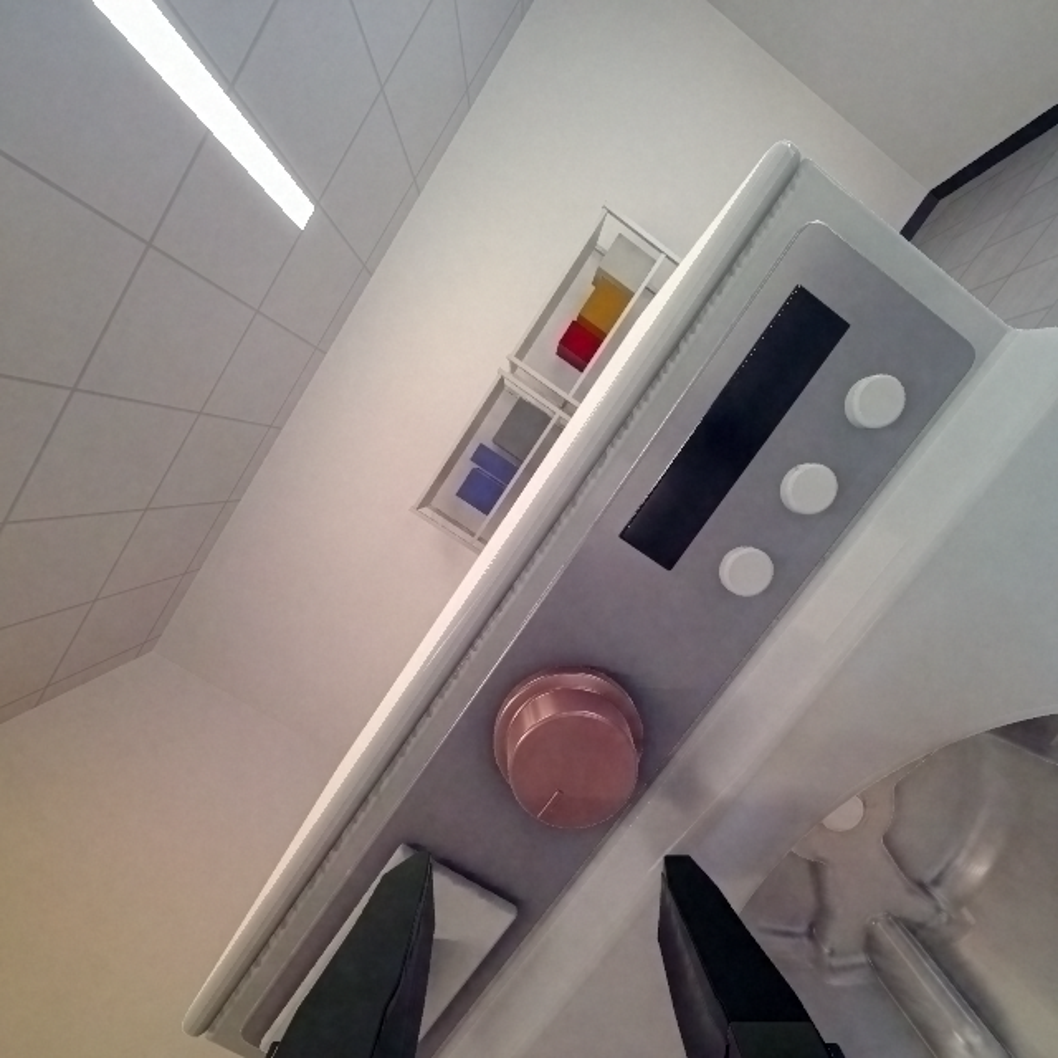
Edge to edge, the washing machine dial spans 49 mm.
